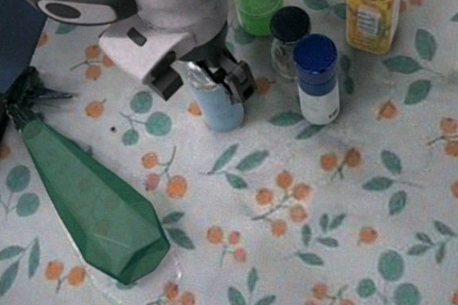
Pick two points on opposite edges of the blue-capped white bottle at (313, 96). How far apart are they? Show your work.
True span ≈ 4.6 cm
Edges: (300, 98), (338, 94)
Span in the image = √((338 - 300)² + (98 - 94)²) = 38 px
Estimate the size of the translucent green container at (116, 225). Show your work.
True span ≈ 20.5 cm
Edges: (63, 135), (143, 276)
Span in the image = √((143 - 63)² + (276 - 135)²) = 162 px
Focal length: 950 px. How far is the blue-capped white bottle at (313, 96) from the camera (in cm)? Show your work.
Depth = focal length · true span / span in the image = 950 · 4.6 / 38 = 115.0 cm
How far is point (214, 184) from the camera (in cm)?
117.9
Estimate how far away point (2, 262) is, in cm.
117.2
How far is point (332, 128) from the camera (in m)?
1.19
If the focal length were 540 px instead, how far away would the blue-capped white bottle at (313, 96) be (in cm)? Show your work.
Depth = focal length · true span / span in the image = 540 · 4.6 / 38 = 65.4 cm
